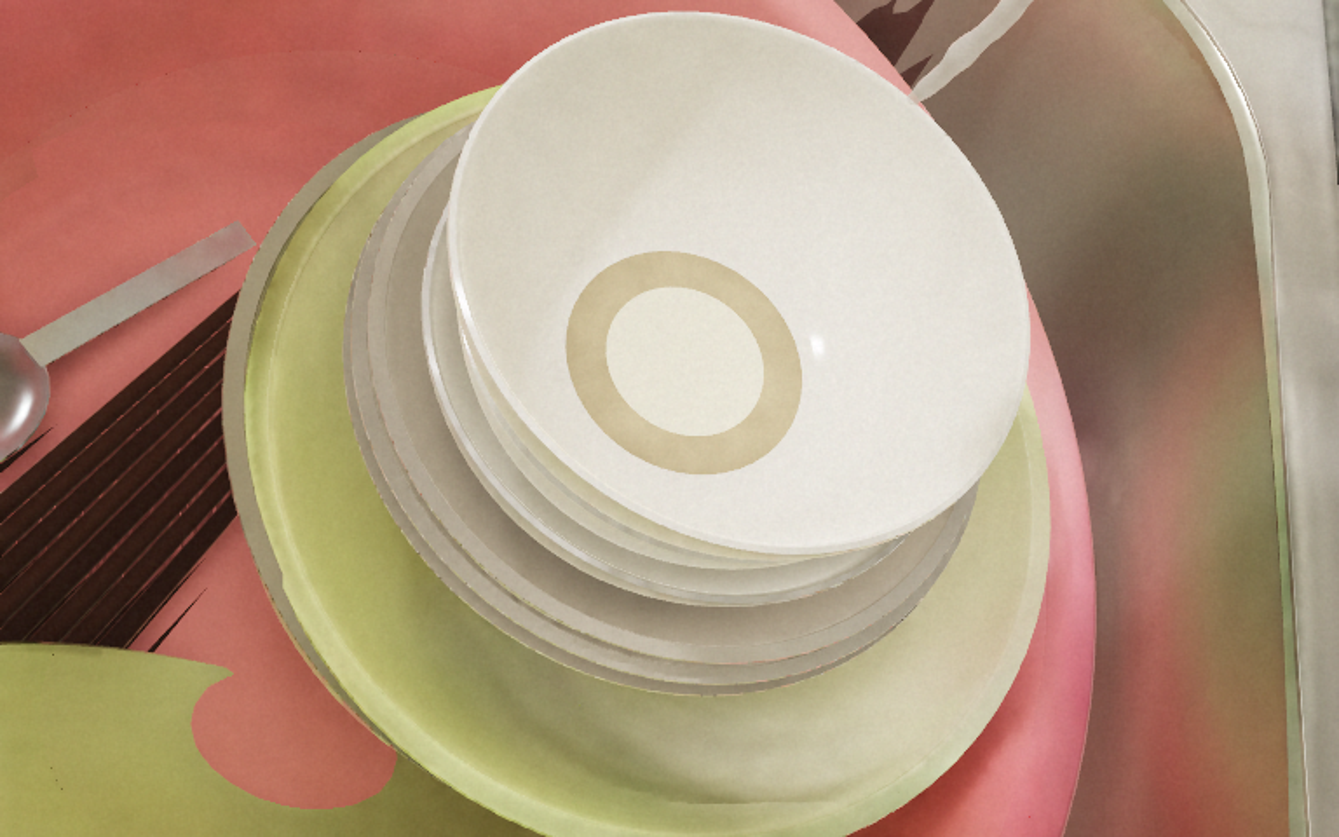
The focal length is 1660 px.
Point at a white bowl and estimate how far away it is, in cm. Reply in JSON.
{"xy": [748, 222], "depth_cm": 41.6}
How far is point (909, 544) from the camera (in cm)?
40.6
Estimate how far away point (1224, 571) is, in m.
0.40
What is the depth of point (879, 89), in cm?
39.4
